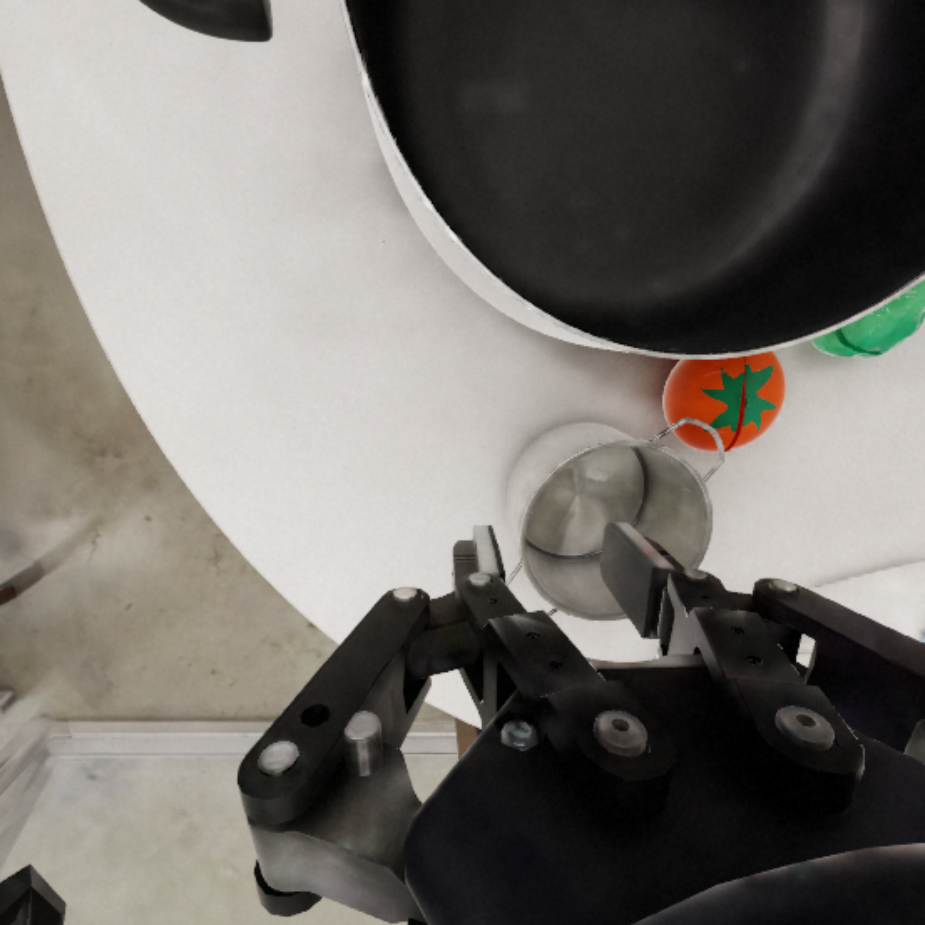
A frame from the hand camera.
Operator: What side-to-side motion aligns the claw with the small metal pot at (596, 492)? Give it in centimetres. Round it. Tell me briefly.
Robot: Around 6cm to the right.
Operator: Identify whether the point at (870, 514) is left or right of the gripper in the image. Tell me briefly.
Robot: It's right for the point at (870, 514).
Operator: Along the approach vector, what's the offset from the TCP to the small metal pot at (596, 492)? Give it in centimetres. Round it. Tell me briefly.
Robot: Close to 13cm.
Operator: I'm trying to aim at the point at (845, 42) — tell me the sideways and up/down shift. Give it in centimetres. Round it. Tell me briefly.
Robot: Correction is 15cm to the right and 20cm up.
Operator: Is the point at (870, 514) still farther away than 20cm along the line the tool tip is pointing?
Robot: no
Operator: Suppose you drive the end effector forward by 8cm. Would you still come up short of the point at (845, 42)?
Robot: yes
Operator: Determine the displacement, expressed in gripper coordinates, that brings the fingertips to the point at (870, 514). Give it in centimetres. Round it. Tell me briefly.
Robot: Move the gripper 24cm to the right, 4cm down and 13cm forward.
